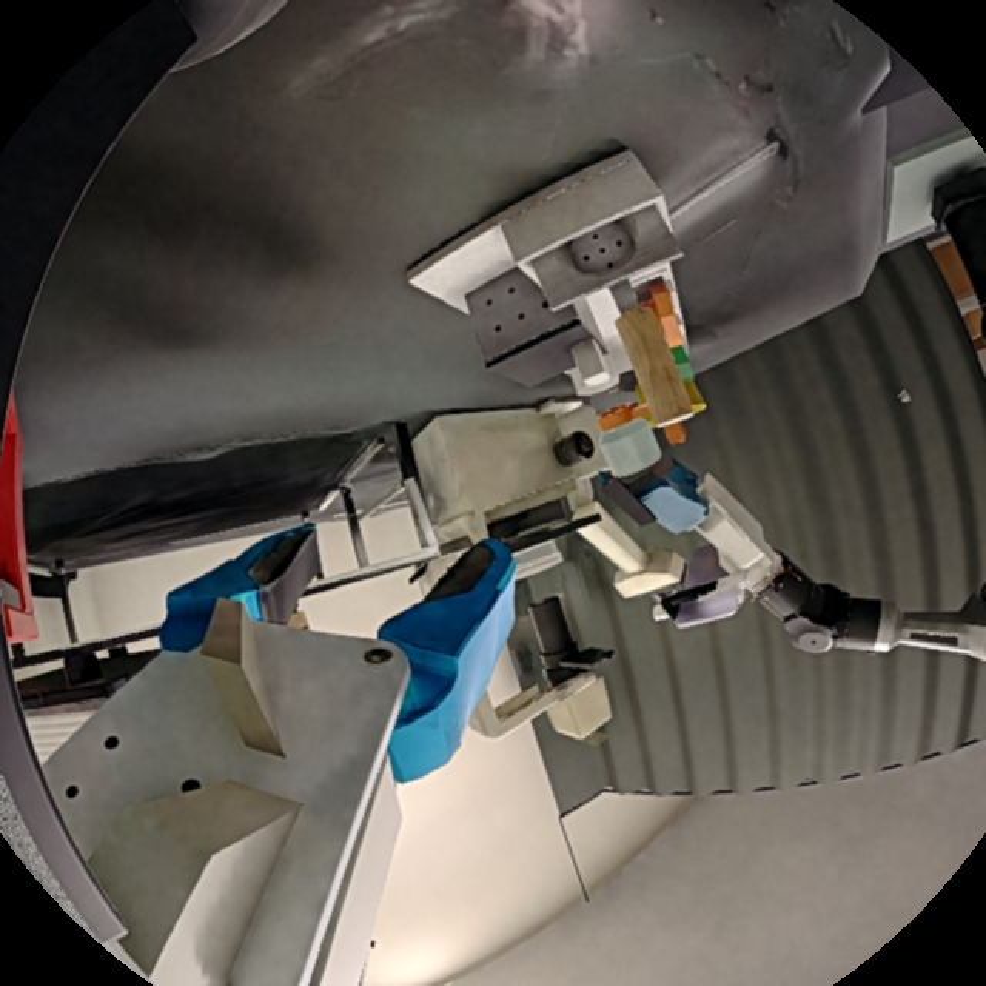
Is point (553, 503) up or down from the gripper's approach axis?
down
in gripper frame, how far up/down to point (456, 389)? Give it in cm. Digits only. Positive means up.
7
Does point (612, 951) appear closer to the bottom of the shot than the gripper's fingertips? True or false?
true
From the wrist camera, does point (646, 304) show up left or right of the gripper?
right
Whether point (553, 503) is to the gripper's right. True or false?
true
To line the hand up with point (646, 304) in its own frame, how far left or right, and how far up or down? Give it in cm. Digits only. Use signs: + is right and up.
(15, 14)
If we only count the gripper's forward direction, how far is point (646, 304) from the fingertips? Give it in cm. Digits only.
12
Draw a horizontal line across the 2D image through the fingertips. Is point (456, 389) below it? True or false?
false
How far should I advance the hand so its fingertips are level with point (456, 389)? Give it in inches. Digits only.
9
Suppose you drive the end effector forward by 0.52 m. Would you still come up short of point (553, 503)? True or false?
false
